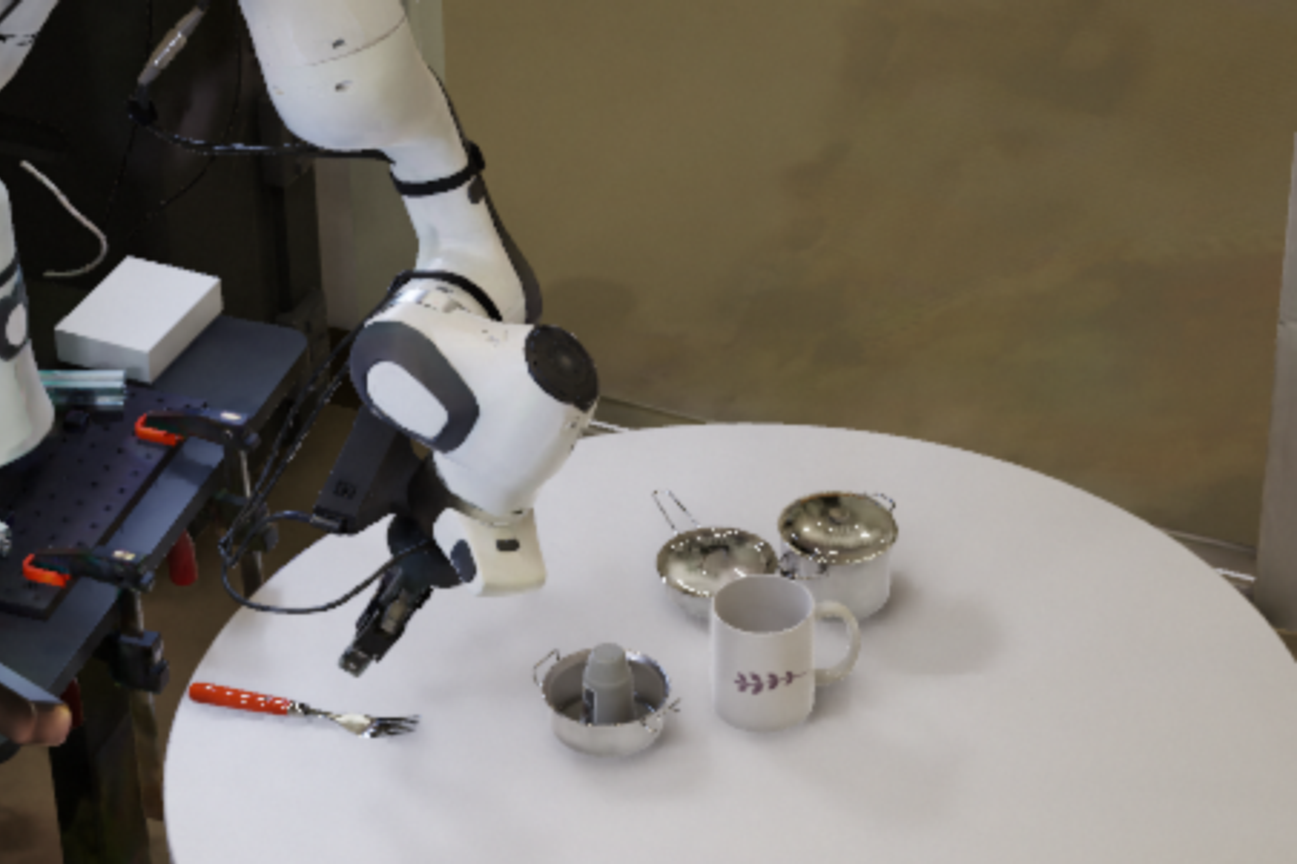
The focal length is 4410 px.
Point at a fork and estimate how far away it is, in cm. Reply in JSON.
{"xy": [233, 696], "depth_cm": 353.4}
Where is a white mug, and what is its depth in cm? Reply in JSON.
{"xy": [753, 675], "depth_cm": 344.9}
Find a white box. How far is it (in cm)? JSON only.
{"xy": [144, 343], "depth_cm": 370.3}
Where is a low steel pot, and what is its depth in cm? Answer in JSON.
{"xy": [560, 696], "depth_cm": 351.7}
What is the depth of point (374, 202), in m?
5.001
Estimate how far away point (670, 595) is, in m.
3.616
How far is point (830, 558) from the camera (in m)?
3.542
